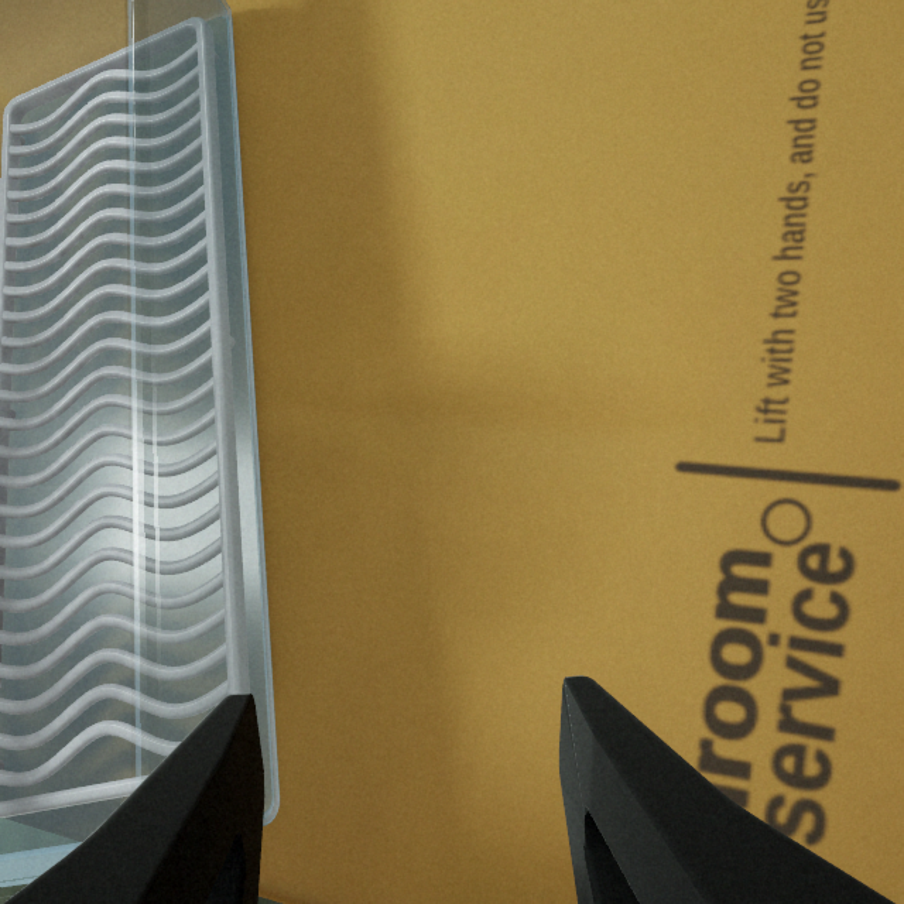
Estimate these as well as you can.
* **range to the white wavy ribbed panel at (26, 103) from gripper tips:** 32.4 centimeters
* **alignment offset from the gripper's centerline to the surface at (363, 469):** 1.0 centimeters left, 4.4 centimeters down
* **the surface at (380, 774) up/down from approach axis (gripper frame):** 9.8 centimeters down
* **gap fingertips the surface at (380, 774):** 13.3 centimeters
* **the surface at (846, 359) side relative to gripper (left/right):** right
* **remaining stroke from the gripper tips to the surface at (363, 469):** 14.9 centimeters
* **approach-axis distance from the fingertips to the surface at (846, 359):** 11.9 centimeters
